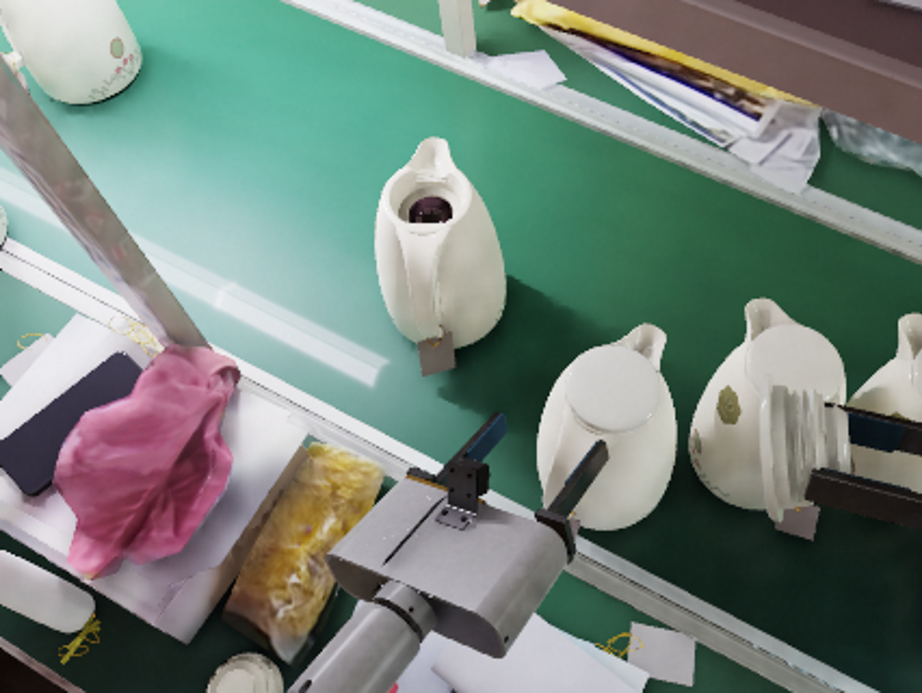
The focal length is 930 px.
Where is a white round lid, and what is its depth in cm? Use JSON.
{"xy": [786, 455], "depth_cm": 50.7}
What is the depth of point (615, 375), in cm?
83.2
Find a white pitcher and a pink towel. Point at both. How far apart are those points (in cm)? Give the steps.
White pitcher: pixel (440, 278), depth ≈ 95.8 cm
Pink towel: pixel (135, 462), depth ≈ 82.0 cm
Gap across the image ≈ 30.5 cm
Depth gap = 95.8 - 82.0 = 13.8 cm
Total distance = √(gap across the image² + depth gap²) = √(30.5² + 13.8²) = 33.5 cm
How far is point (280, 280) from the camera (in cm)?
113.3
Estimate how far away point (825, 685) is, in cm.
91.0
